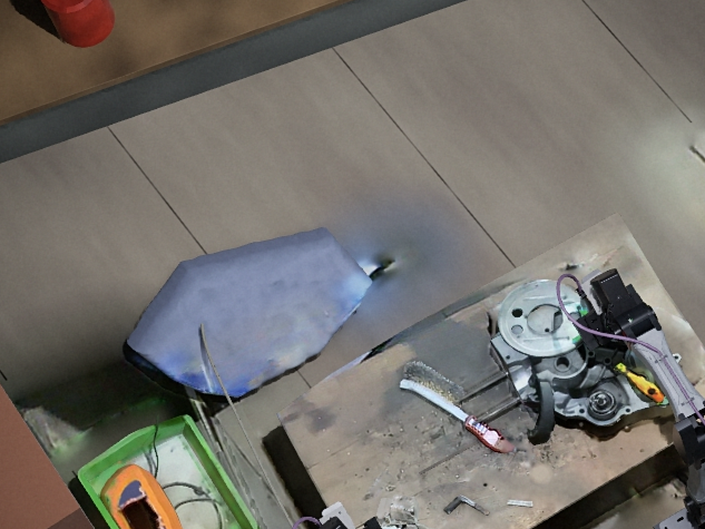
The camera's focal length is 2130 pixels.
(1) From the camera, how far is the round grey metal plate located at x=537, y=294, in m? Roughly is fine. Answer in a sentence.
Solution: The z-distance from the camera to the round grey metal plate located at x=537, y=294 is 4.4 metres.
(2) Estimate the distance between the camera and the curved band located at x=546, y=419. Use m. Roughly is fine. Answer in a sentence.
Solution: The curved band located at x=546, y=419 sits 4.3 metres from the camera.
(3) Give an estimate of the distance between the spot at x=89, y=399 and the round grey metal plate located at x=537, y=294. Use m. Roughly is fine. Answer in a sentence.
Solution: Measured point to point, the spot at x=89, y=399 and the round grey metal plate located at x=537, y=294 are 1.1 metres apart.
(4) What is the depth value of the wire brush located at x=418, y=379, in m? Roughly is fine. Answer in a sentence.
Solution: The wire brush located at x=418, y=379 is at a depth of 4.5 metres.
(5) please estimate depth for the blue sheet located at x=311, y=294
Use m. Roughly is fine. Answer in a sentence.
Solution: The depth at the blue sheet located at x=311, y=294 is 4.7 metres.
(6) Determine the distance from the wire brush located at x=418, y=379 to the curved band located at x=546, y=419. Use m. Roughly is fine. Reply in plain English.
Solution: Straight-line distance, the wire brush located at x=418, y=379 to the curved band located at x=546, y=419: 0.3 metres.
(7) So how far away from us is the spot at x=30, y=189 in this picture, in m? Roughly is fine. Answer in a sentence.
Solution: From the look of it, the spot at x=30, y=189 is 5.0 metres from the camera.
